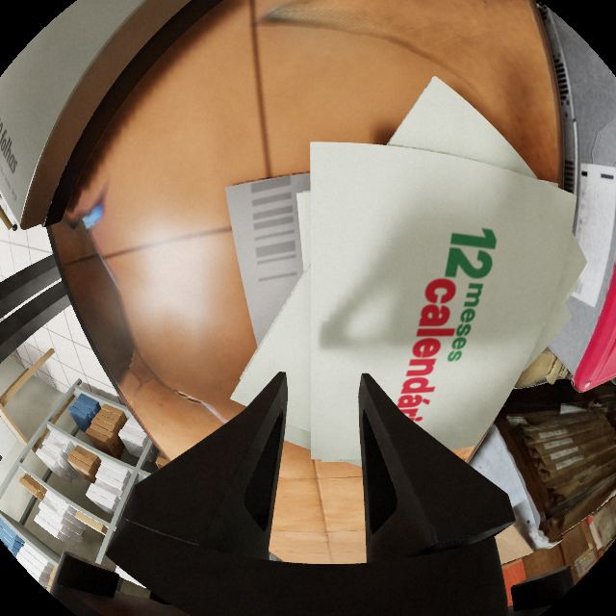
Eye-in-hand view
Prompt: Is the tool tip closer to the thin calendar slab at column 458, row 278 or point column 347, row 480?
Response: the thin calendar slab at column 458, row 278

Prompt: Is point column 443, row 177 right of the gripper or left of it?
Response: right

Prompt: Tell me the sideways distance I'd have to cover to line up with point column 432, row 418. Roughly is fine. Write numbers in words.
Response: right by seven centimetres

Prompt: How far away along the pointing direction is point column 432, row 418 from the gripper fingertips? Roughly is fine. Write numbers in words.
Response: two centimetres

